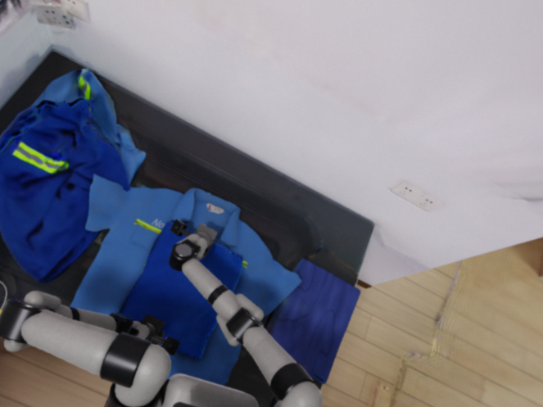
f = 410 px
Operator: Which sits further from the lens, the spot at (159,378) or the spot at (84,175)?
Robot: the spot at (84,175)
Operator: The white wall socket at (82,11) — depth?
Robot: approx. 128.9 centimeters
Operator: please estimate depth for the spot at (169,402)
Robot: approx. 79.7 centimeters
